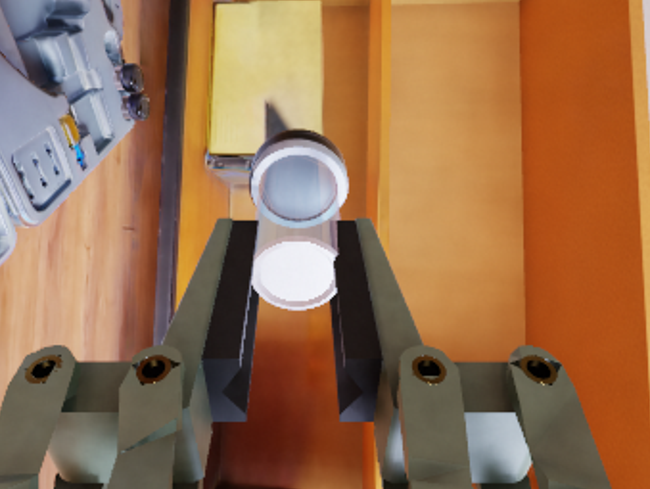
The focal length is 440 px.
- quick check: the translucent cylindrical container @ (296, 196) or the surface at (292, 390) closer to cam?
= translucent cylindrical container @ (296, 196)
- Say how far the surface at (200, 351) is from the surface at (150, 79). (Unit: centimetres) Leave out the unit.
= 84.4
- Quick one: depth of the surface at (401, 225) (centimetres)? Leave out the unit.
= 103.3
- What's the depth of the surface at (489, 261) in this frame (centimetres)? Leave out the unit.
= 102.7
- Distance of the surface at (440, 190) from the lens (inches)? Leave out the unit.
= 40.6
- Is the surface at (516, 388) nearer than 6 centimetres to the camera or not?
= Nope.
